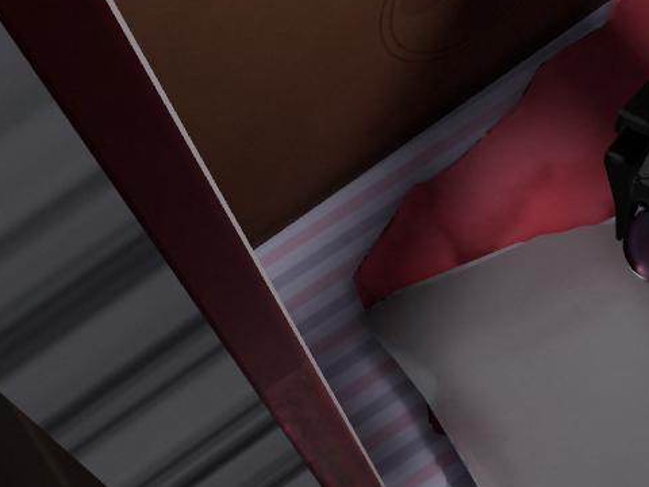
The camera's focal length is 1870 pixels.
further back: point (185, 221) or point (511, 176) = point (511, 176)
estimated depth of point (594, 452) (centimeters) = 151
measured depth of point (463, 206) (centimeters) = 162
camera depth of point (552, 311) (centimeters) = 155
